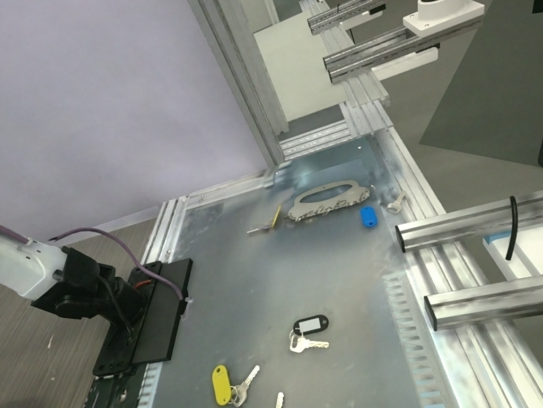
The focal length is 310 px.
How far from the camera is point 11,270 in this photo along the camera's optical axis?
39.4cm

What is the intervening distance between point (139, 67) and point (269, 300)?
47.7cm

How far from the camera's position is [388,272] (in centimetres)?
42.4

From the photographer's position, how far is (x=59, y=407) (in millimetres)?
473

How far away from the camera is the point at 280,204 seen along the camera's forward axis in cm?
60.8

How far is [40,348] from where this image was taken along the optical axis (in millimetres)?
581

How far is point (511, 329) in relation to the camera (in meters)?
0.327

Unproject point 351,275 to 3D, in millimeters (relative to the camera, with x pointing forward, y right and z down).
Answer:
(441, 116, 104)

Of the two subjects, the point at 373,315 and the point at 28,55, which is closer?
the point at 373,315

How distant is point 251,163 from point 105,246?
0.412 meters

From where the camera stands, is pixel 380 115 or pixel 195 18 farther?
pixel 380 115

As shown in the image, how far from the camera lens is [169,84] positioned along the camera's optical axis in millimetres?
588

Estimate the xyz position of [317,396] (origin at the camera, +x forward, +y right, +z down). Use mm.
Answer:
(350, 53, 220)

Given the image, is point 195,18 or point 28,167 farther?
point 28,167

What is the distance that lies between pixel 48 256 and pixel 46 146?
370mm

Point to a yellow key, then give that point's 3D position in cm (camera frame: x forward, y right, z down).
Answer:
(223, 391), at (38.8, -6.1, 23.8)

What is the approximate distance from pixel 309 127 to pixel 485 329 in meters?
0.578

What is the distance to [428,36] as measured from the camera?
2.668 feet

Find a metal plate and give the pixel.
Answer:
(318,207)
